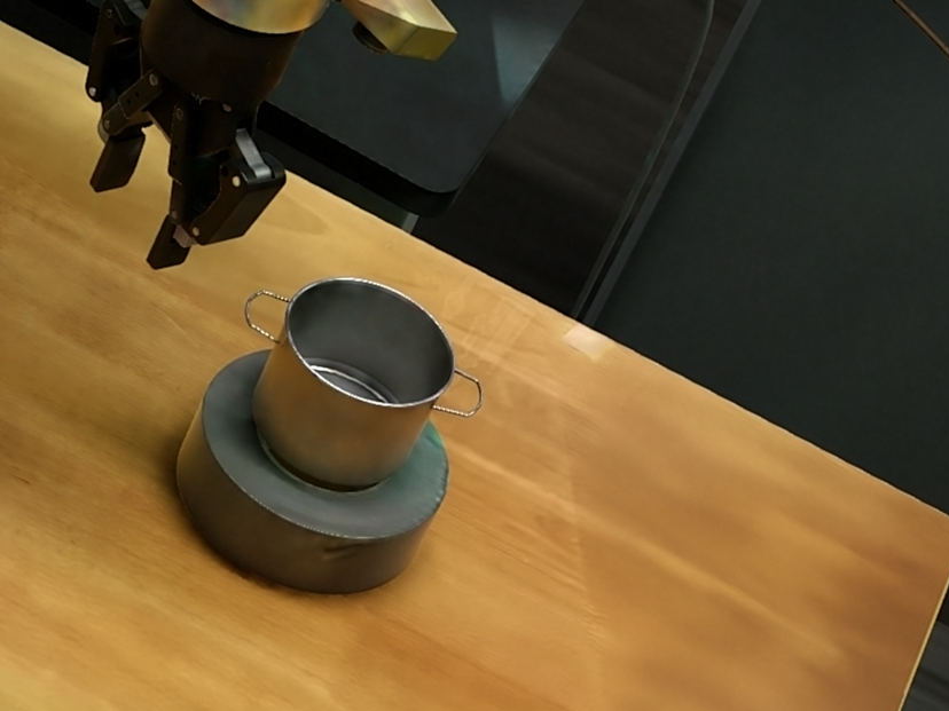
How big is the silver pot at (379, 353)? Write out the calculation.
Physical size ≈ 11.2 cm
Edge pixels: (260, 433), (423, 308)
Size in pixels = √((423 - 260)² + (433 - 308)²) = 205 px
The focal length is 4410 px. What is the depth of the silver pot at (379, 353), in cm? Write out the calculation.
Depth = focal length · physical size / size in pixels = 4410 · 11.2 / 205 = 240.9 cm
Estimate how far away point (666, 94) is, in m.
4.050
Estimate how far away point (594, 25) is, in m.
4.083
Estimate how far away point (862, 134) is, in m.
3.294
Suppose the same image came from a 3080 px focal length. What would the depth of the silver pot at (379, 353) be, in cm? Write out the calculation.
Depth = focal length · physical size / size in pixels = 3080 · 11.2 / 205 = 168.3 cm
